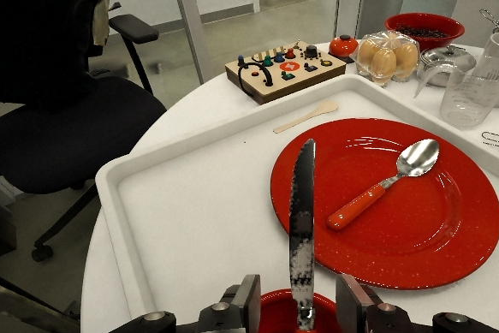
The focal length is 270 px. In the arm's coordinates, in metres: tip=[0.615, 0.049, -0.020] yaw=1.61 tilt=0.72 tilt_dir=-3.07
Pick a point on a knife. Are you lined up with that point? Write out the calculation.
Knife: at (305, 270)
Going straight down, the gripper lands at: (296, 332)
Offset right in the image ≈ 0.005 m
Offset up in the image ≈ 0.031 m
Image right, in the arm's axes = (cos(yaw), sin(yaw)) = (cos(1.61), sin(1.61)) = (-0.039, 0.999)
Image up, in the arm's axes = (-sin(yaw), cos(yaw)) = (-0.999, -0.039)
Move = offset right · image right + offset up · image up = 0.005 · (-0.039, 0.999) + 0.031 · (-0.999, -0.039) = (-0.031, 0.004) m
Goal = tip + move = (0.615, 0.049) + (-0.031, 0.004) = (0.584, 0.053) m
Length of the move = √((-0.031)² + 0.004²) = 0.031 m
Lined up (within 0.02 m)? 0.031 ≥ 0.02, so no
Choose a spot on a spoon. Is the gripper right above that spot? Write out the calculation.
Spoon: at (416, 164)
Going straight down, the gripper lands at: (296, 332)
Offset right in the image ≈ 0.164 m
Offset up in the image ≈ 0.217 m
Image right, in the arm's axes = (cos(yaw), sin(yaw)) = (cos(1.61), sin(1.61)) = (-0.039, 0.999)
Image up, in the arm's axes = (-sin(yaw), cos(yaw)) = (-0.999, -0.039)
Move = offset right · image right + offset up · image up = 0.164 · (-0.039, 0.999) + 0.217 · (-0.999, -0.039) = (-0.223, 0.155) m
Goal = tip + move = (0.615, 0.049) + (-0.223, 0.155) = (0.392, 0.204) m
Length of the move = √((-0.223)² + 0.155²) = 0.272 m
Lined up (within 0.02 m)? 0.272 ≥ 0.02, so no
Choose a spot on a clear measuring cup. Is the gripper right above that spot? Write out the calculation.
Clear measuring cup: at (483, 80)
Going straight down, the gripper lands at: (296, 332)
Offset right in the image ≈ 0.255 m
Offset up in the image ≈ 0.301 m
Image right, in the arm's axes = (cos(yaw), sin(yaw)) = (cos(1.61), sin(1.61)) = (-0.039, 0.999)
Image up, in the arm's axes = (-sin(yaw), cos(yaw)) = (-0.999, -0.039)
Move = offset right · image right + offset up · image up = 0.255 · (-0.039, 0.999) + 0.301 · (-0.999, -0.039) = (-0.311, 0.243) m
Goal = tip + move = (0.615, 0.049) + (-0.311, 0.243) = (0.304, 0.292) m
Length of the move = √((-0.311)² + 0.243²) = 0.395 m
Lined up (within 0.02 m)? 0.395 ≥ 0.02, so no
